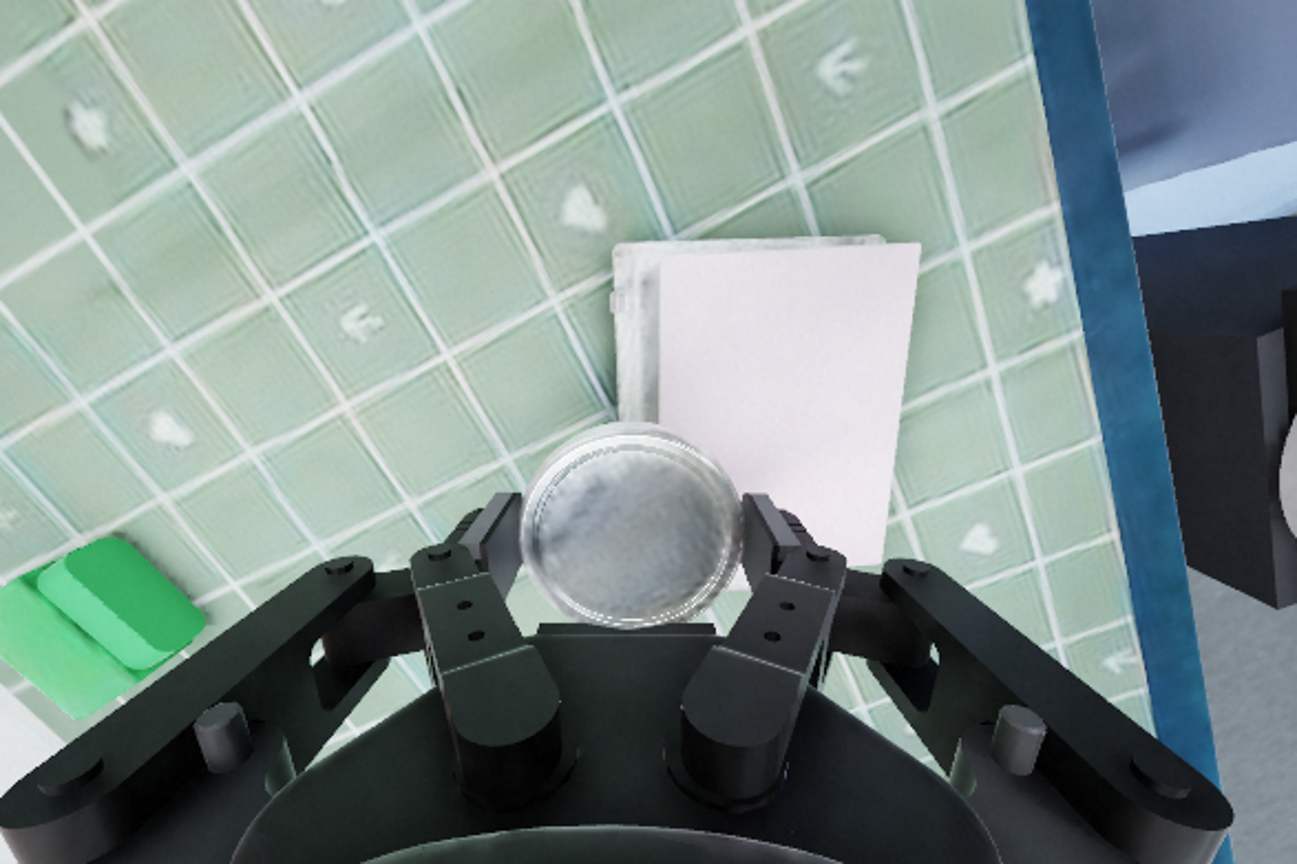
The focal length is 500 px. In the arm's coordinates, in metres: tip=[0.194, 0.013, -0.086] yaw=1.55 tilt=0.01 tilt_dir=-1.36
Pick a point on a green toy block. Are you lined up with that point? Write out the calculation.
Green toy block: pixel (78, 633)
Going straight down, the gripper lands at: (632, 516)
Offset right in the image ≈ -0.233 m
Offset up in the image ≈ -0.068 m
Image right, in the arm's axes = (cos(yaw), sin(yaw)) = (cos(1.55), sin(1.55)) = (0.021, 1.000)
Image up, in the arm's axes = (-sin(yaw), cos(yaw)) = (-1.000, 0.021)
Move = offset right × image right + offset up × image up = -0.233 × (0.021, 1.000) + (-0.068) × (-1.000, 0.021) = (0.063, -0.234) m
Goal = tip + move = (0.194, 0.013) + (0.063, -0.234) = (0.257, -0.221) m
Distance to move = √(0.063² + (-0.234)²) = 0.242 m
Lined up (within 0.02 m)? 0.242 ≥ 0.02, so no
